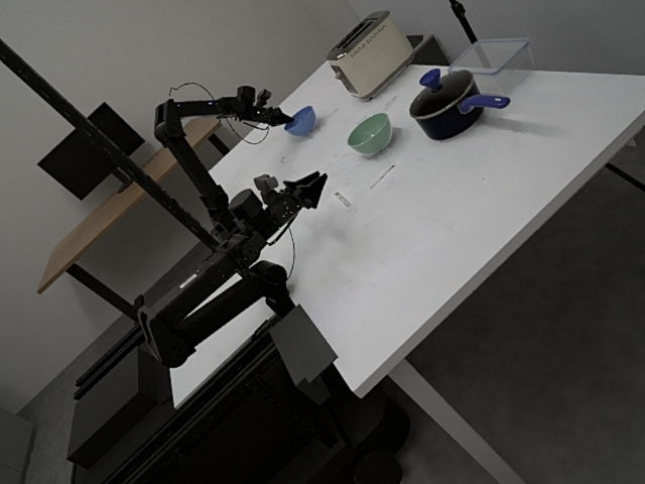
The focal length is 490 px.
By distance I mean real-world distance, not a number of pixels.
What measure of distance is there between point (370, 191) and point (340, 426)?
74.6cm

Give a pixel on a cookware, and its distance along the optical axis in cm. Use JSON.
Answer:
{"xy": [457, 82], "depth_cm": 109.8}

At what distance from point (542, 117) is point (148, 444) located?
114.6 centimetres

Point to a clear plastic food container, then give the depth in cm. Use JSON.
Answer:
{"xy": [493, 85], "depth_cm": 110.4}

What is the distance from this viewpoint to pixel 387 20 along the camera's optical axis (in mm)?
1499

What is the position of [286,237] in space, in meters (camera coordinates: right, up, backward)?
(-0.096, 0.012, -1.313)

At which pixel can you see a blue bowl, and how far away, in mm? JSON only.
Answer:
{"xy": [304, 120], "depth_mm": 1685}

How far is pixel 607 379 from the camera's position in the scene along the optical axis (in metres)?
1.305

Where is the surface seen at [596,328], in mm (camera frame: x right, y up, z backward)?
(797, -251, -1419)

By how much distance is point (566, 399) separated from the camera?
1.335m

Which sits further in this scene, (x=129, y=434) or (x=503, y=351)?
(x=503, y=351)

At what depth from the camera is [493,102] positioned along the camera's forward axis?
935mm

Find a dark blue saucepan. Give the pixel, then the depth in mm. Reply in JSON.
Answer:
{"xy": [466, 117], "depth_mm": 1090}

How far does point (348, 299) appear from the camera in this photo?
966 mm

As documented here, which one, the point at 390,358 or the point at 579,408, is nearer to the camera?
the point at 390,358

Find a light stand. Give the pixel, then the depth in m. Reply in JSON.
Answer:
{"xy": [455, 5], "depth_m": 1.513}

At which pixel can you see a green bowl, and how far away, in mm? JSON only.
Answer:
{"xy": [367, 131], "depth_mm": 1362}

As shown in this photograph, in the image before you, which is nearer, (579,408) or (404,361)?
(404,361)

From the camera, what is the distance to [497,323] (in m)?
1.642

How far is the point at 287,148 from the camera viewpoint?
178.4cm

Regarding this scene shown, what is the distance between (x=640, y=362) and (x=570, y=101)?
764 millimetres

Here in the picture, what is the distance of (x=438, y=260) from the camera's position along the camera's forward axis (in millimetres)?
879

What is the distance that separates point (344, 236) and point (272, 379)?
550mm
